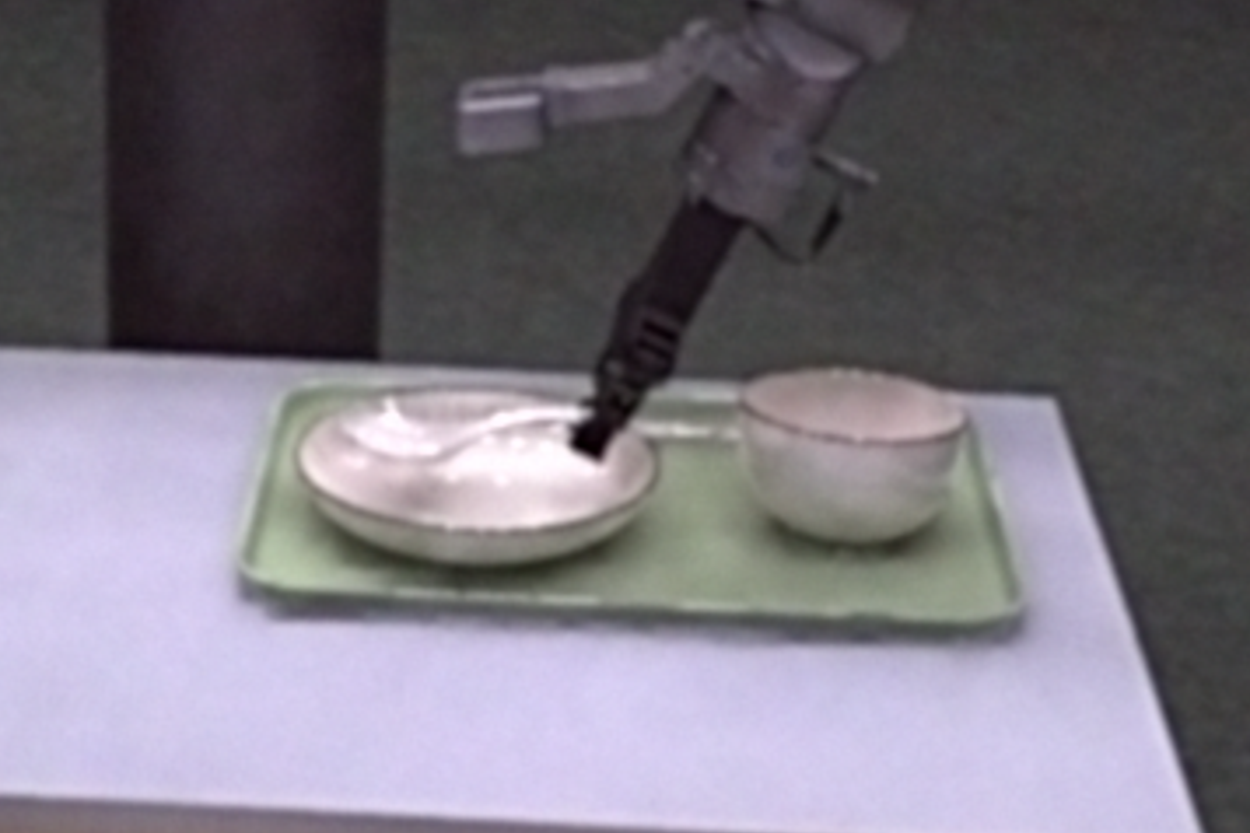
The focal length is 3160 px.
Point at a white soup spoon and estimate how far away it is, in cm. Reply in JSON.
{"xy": [432, 439], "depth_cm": 157.5}
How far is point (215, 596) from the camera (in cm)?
149.0
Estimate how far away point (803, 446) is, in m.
1.51
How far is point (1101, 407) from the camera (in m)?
3.41
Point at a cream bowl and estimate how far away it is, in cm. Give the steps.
Location: (814, 460)
Edges: (742, 462), (958, 462)
Apparent span = 958 - 742 = 216 px
True span ≈ 10.4 cm
Distance = focal length * true span / apparent span = 3160 * 10.4 / 216 = 152.1 cm
